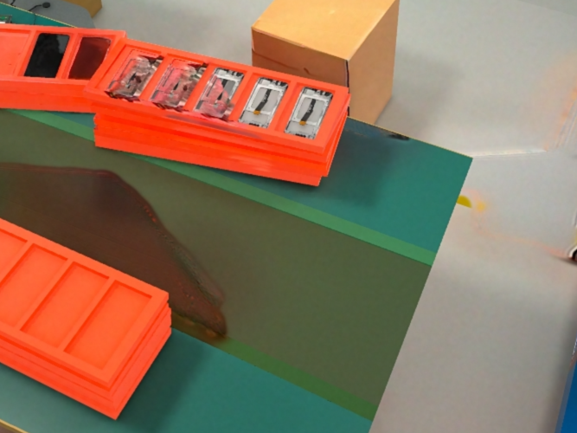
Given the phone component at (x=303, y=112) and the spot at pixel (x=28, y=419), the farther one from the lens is the phone component at (x=303, y=112).
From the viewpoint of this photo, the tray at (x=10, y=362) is 1.48 meters away.
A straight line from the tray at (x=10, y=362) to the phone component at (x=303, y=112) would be 0.78 meters long.
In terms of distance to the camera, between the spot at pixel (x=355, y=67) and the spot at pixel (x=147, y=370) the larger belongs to the spot at pixel (x=355, y=67).
